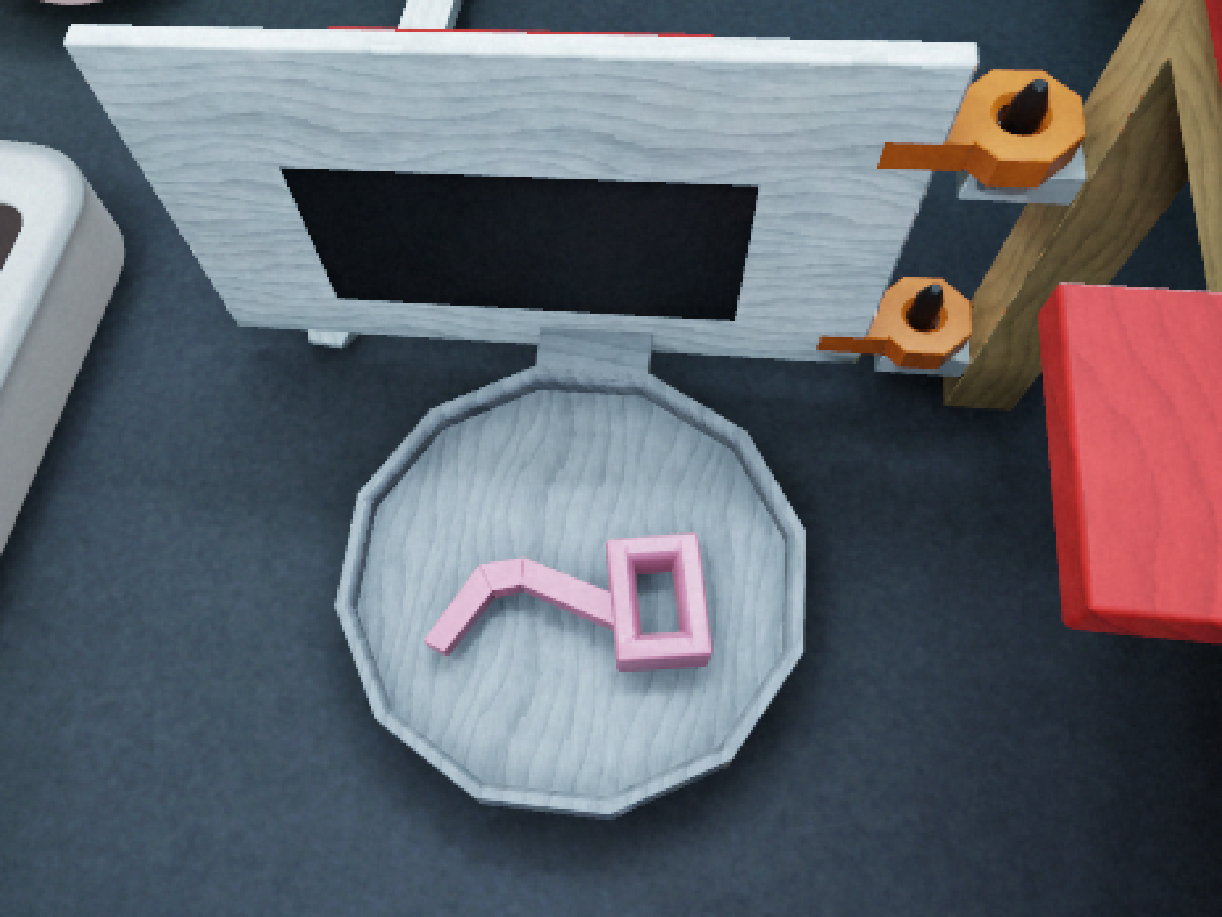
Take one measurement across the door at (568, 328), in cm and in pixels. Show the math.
Real size ≈ 16.3 cm
Edges: (559, 814), (575, 31)
Apparent size = √((575 - 559)² + (814 - 31)²) = 783 px
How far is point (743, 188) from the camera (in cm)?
21.8
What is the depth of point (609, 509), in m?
0.262
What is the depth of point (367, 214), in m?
0.243
